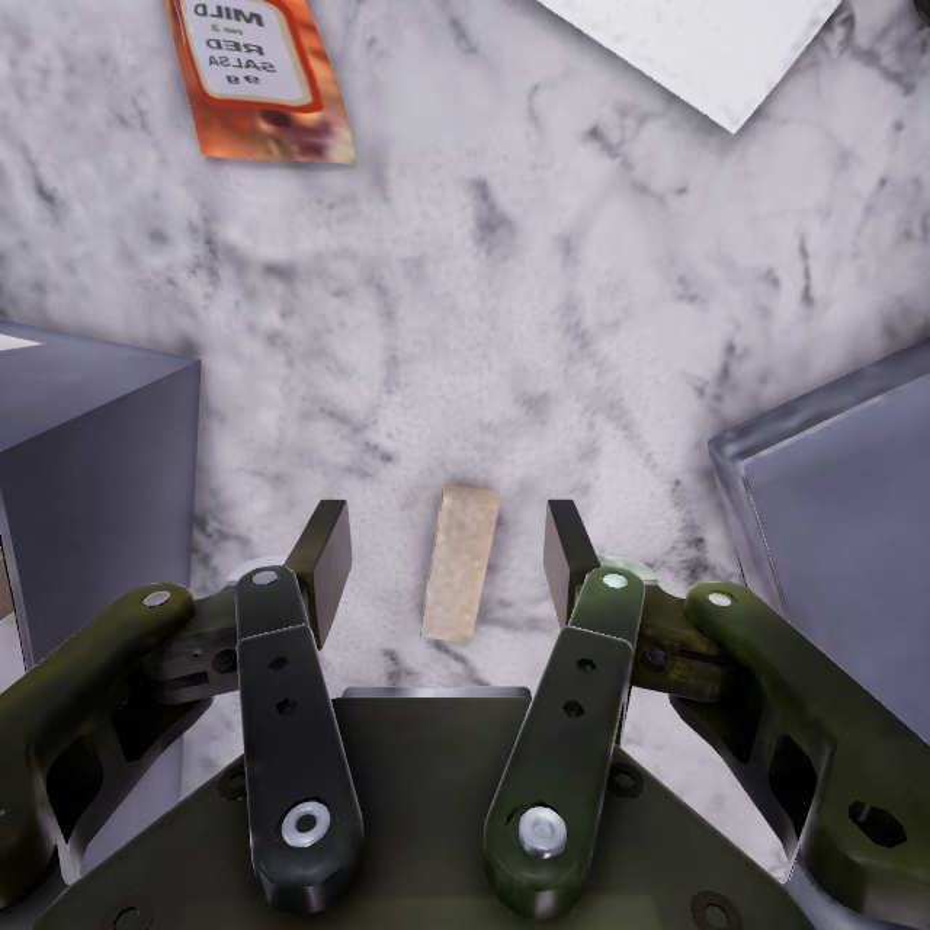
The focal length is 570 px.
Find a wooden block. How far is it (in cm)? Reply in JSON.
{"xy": [465, 516], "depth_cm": 25.2}
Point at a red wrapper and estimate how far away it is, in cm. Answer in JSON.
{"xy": [253, 98], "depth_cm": 19.9}
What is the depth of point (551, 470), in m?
0.261
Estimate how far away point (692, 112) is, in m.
0.211
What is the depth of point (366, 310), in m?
0.233
